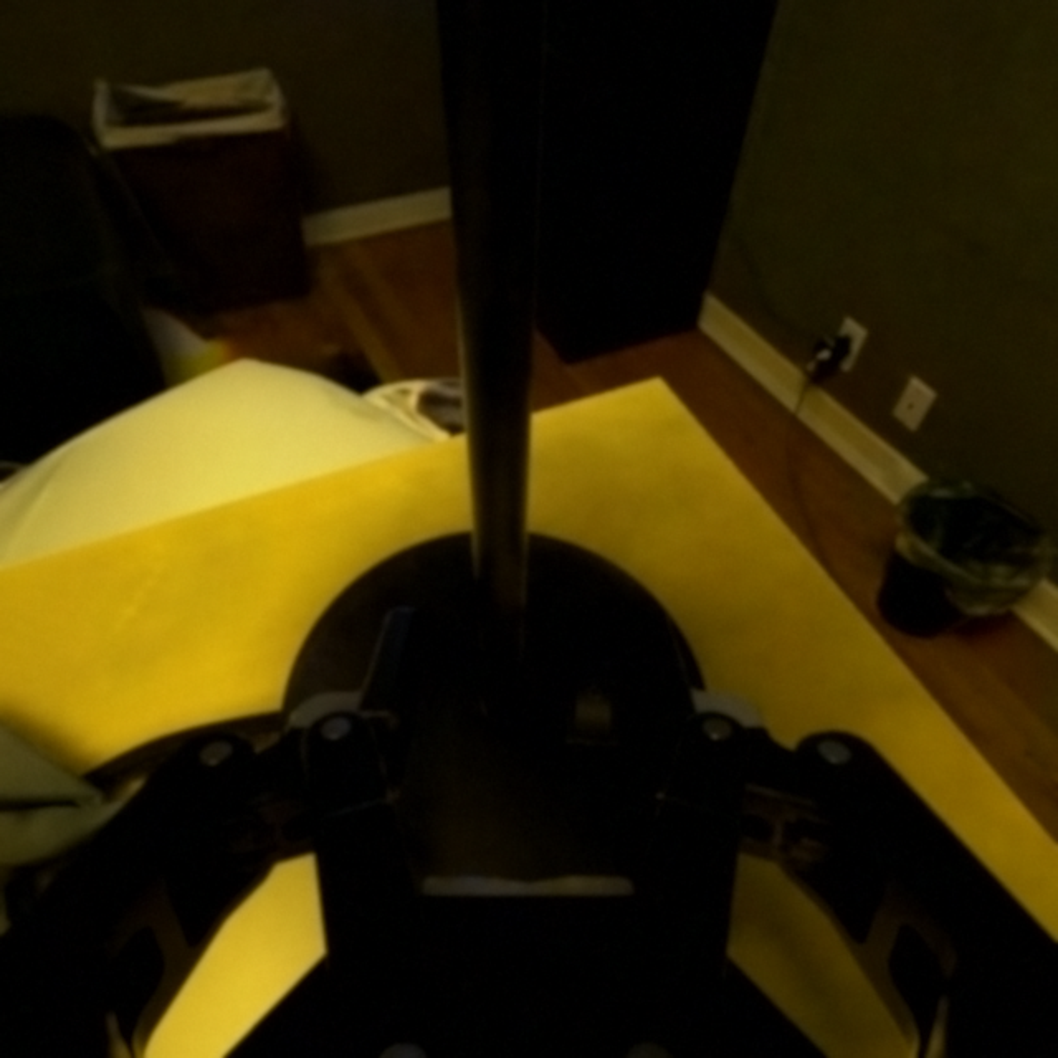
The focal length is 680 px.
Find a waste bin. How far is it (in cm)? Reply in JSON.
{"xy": [953, 523], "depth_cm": 140.6}
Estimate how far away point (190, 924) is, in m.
0.110
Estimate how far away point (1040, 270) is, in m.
1.274
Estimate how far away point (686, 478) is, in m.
0.282
